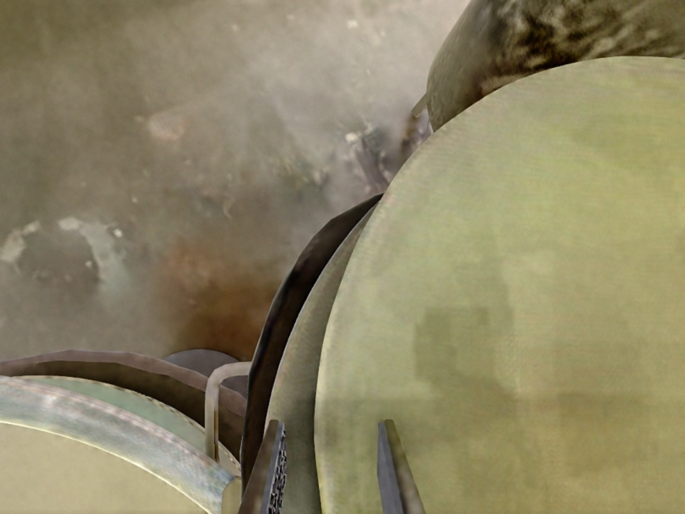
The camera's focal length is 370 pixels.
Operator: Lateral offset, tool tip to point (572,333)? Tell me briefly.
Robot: That's 0.112m to the right.
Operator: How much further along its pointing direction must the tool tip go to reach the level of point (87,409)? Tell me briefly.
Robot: 0.066m from the fingertips.
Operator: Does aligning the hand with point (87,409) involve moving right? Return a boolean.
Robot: false
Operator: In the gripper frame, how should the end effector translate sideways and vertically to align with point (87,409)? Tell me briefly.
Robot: Move the gripper 0.148m to the left and 0.026m down.
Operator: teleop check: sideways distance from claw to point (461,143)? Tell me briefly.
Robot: From here, 0.066m to the right.
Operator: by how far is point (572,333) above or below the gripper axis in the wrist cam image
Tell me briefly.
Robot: 0.039m up relative to the gripper axis.
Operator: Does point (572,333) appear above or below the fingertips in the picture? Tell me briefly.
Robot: Point (572,333) appears above the fingertips in the picture.
